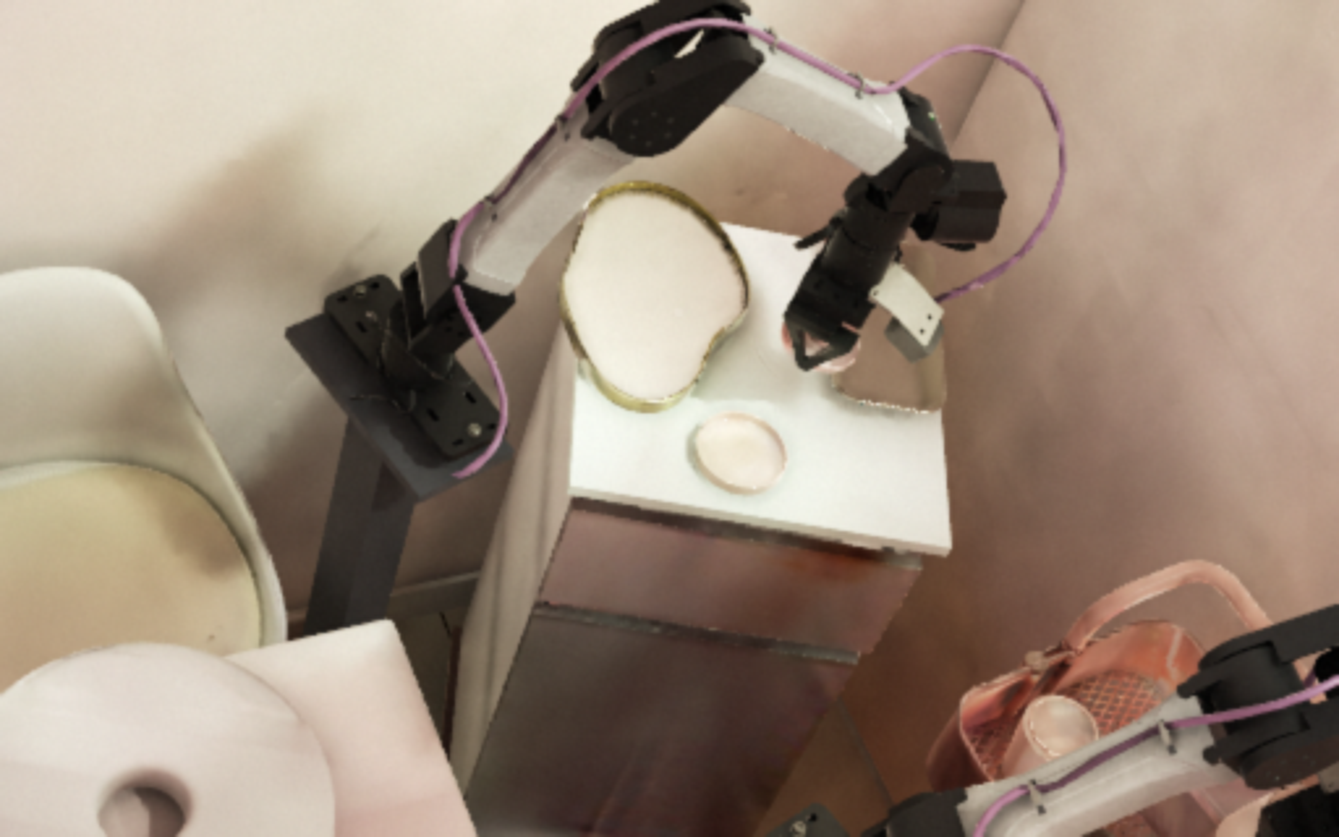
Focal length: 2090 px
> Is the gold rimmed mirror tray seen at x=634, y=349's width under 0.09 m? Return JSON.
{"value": false}
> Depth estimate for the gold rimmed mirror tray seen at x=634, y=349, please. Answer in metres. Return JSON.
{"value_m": 1.97}
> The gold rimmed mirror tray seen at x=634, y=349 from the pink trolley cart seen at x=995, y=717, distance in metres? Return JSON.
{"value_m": 0.51}
